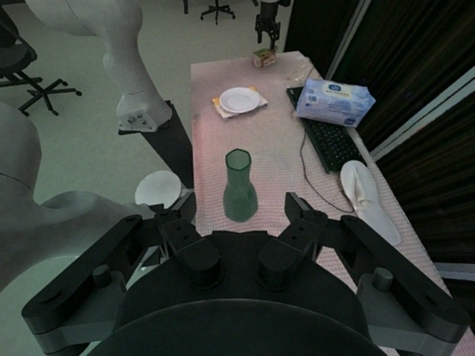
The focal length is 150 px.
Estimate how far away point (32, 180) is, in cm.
18.9
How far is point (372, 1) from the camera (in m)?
0.700
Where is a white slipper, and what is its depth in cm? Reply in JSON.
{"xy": [366, 188], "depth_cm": 48.0}
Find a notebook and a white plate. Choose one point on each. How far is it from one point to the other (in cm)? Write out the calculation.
Notebook: at (225, 114), depth: about 64.4 cm
White plate: at (250, 99), depth: about 68.4 cm
Difference across the image: about 13.6 cm
Depth difference = 68.4 - 64.4 = 4.0 cm
Total distance = sqrt(difference across the image^2 + depth difference^2) = sqrt(13.6^2 + 4.0^2) = 14.2 cm
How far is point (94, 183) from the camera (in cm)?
137.2
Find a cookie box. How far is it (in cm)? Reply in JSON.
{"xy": [260, 55], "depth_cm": 78.0}
